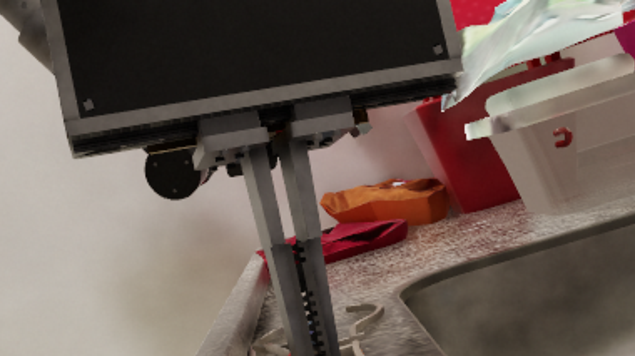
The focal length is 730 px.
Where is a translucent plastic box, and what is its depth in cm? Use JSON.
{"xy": [587, 154], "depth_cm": 55.3}
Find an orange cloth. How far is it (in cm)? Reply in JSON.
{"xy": [430, 196], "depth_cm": 77.5}
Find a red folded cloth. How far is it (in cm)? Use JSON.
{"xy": [346, 238], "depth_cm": 72.6}
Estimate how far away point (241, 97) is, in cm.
28.0
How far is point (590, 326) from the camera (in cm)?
50.3
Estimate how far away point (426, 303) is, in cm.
50.4
